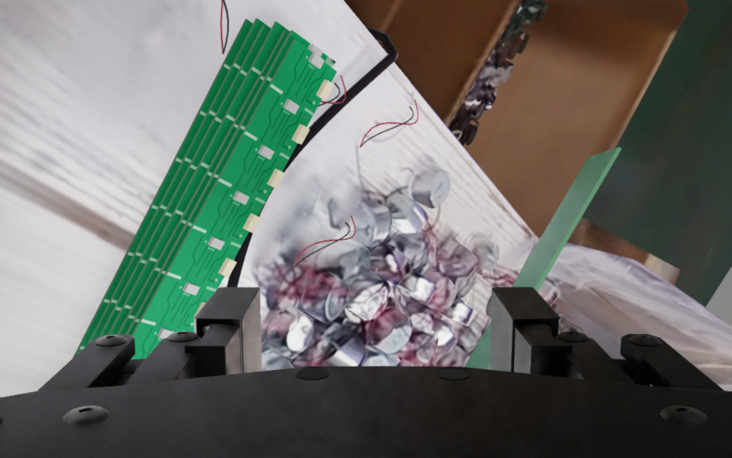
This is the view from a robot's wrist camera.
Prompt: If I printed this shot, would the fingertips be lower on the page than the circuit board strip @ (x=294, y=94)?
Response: Yes

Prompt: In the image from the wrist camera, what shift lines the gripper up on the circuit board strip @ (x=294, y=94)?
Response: Left 32 mm, then up 36 mm

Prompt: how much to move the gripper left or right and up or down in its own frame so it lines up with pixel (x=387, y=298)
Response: Right 10 mm, then down 77 mm

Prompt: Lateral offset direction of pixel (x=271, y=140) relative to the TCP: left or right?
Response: Left

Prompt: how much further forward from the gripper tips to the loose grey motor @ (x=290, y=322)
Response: 288 mm

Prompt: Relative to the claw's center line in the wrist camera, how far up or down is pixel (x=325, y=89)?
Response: Up 38 mm

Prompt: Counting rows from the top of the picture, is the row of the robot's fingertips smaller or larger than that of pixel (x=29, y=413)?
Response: Smaller

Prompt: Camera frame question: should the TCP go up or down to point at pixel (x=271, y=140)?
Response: Up

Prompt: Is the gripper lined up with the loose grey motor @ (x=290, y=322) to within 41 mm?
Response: No

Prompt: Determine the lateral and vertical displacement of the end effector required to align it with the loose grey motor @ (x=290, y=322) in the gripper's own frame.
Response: Left 40 mm, then down 81 mm

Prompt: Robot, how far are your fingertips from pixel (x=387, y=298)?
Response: 330 mm

